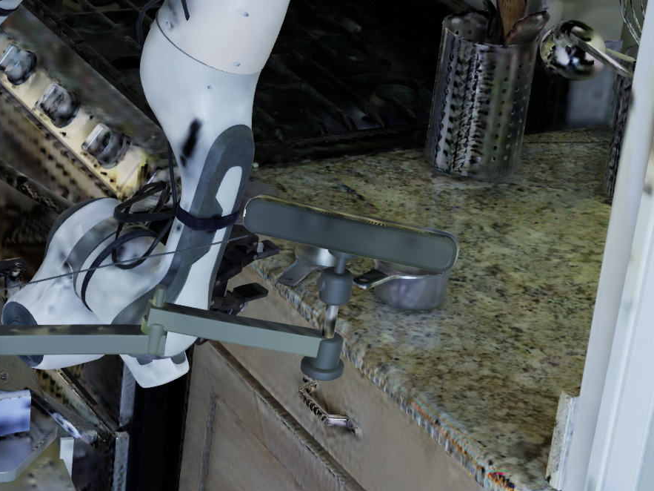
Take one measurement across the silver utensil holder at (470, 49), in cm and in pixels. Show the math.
Actual size ≈ 11.8 cm
Opposite edges: (434, 87), (528, 103)
Size in the image = √((528 − 434)² + (103 − 87)²) = 95 px
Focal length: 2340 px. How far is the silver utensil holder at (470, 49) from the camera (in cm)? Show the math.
Distance from the camera = focal length × actual size / size in the image = 2340 × 11.8 / 95 = 290.7 cm
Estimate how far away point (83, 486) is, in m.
3.088
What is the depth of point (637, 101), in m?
2.062
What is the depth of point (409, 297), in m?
2.553
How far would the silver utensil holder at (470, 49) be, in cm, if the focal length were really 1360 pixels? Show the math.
Distance from the camera = focal length × actual size / size in the image = 1360 × 11.8 / 95 = 168.9 cm
